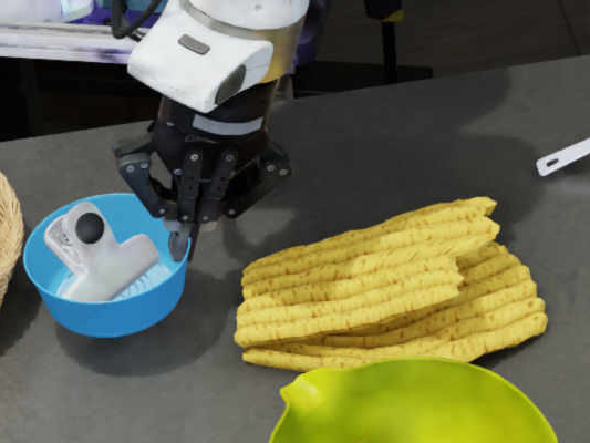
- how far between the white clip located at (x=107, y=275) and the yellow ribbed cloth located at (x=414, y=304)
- 0.22 m.
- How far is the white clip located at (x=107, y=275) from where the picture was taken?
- 1.94 m.
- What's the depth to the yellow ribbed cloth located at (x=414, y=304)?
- 1.89 m.
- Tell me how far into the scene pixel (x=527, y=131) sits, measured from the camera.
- 2.13 m.
